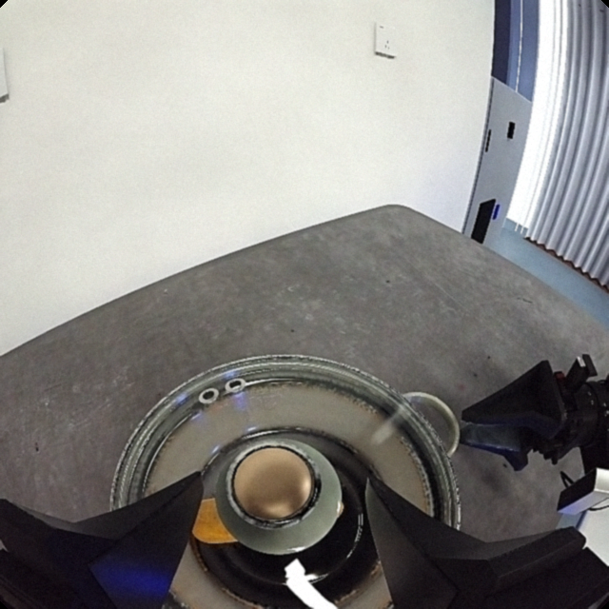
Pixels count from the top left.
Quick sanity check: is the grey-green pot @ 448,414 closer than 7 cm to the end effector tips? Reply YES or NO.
NO.
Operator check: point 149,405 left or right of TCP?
Left.
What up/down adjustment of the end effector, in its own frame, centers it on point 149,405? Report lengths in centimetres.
Down 7.2 cm.
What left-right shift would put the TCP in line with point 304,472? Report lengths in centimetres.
Right 0.9 cm.
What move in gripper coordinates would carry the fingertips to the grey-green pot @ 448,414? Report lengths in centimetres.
Right 12.8 cm / down 2.0 cm / forward 10.9 cm.
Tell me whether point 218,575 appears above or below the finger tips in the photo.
Below.
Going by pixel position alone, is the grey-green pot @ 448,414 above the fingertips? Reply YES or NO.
YES.
